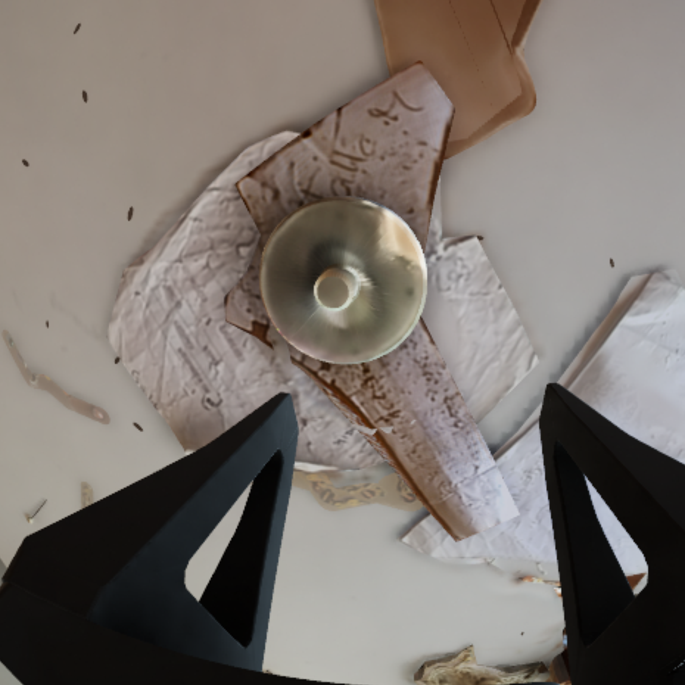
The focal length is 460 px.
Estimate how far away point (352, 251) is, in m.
0.17
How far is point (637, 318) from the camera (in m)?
0.19
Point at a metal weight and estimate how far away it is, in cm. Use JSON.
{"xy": [351, 313], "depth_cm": 18.1}
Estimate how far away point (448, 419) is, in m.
0.20
